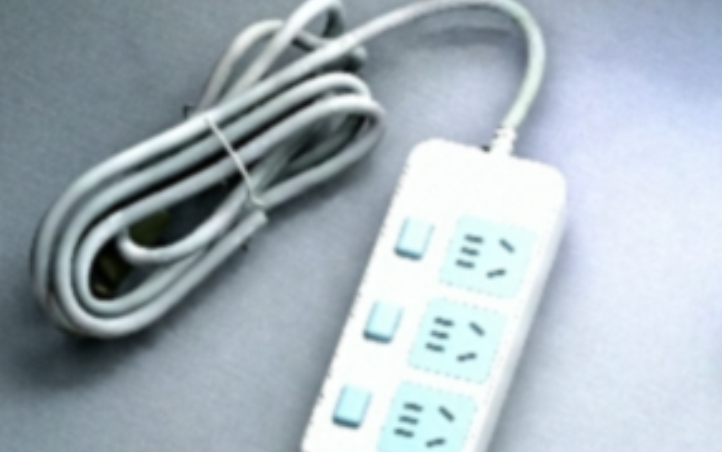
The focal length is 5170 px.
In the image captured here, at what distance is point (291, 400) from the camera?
218.9 cm

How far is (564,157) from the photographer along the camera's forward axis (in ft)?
7.353

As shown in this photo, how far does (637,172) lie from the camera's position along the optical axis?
2.234 meters

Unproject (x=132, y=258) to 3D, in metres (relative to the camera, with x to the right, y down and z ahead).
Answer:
(-0.097, 0.014, 2.197)

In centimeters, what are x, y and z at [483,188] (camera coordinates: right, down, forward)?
(5.2, -1.6, 219.9)

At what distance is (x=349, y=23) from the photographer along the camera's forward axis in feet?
7.497

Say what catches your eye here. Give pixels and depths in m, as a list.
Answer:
- white power strip (478,296): 2.172 m
- grey power strip cable (488,3): 2.259 m
- coiled power strip cable (114,231): 2.191 m

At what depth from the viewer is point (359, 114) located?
2234 mm

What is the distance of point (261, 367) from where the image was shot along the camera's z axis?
2198mm

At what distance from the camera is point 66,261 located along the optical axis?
218.4 centimetres

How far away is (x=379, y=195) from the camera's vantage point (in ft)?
7.343
